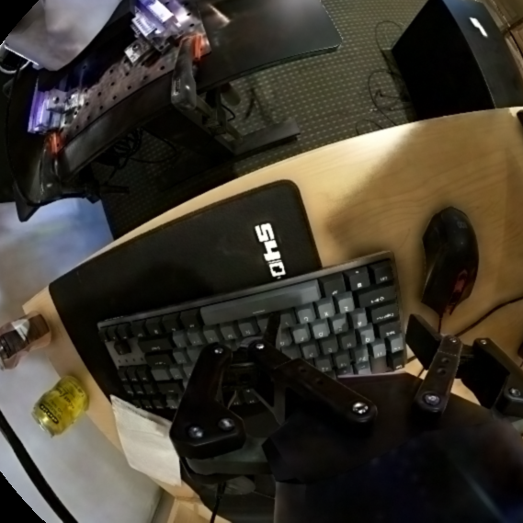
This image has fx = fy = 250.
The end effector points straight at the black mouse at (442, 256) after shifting 109 millimeters right and 32 millimeters up.
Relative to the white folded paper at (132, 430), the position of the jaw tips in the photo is higher.
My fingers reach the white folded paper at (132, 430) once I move 324 millimeters left, 289 millimeters down and 73 millimeters forward.
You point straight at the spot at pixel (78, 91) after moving 342 millimeters left and 265 millimeters up.
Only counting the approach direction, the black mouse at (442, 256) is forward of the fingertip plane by 57 millimeters.
